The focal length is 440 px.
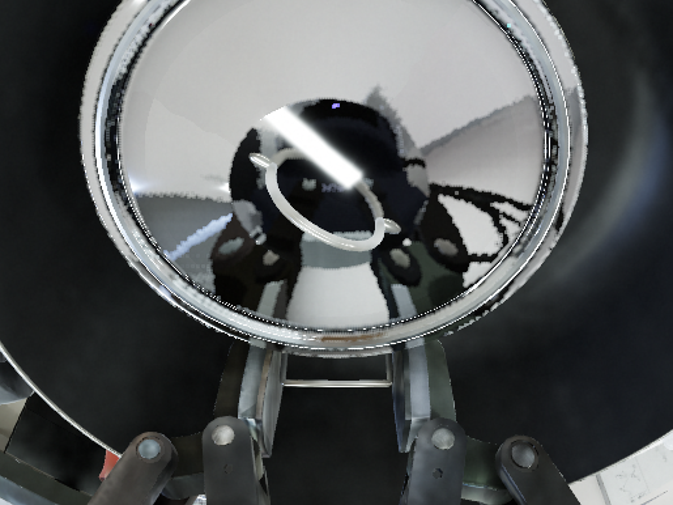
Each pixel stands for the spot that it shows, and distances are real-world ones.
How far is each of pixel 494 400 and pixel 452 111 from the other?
17.3cm

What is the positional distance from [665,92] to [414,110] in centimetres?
14.8

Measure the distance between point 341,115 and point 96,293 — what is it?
0.11 meters

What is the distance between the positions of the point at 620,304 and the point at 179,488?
19.7 centimetres

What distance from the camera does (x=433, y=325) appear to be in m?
0.10

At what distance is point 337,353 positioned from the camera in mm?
109

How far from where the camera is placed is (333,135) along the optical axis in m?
0.07

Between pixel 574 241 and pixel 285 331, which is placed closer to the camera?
pixel 285 331

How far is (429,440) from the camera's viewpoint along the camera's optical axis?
0.09 metres

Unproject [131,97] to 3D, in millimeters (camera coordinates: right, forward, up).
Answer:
(-37, 69, 27)

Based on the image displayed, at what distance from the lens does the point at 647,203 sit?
0.17 metres

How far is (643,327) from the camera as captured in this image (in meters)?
0.16

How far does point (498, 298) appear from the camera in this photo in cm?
9.6

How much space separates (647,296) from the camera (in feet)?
0.54

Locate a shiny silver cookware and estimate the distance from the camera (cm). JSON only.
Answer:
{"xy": [264, 54], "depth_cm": 6.3}

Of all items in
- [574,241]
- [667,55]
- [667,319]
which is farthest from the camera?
[574,241]

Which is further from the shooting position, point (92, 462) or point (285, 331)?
point (92, 462)

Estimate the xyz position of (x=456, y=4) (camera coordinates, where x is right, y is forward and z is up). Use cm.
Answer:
(1.9, 5.8, 3.8)
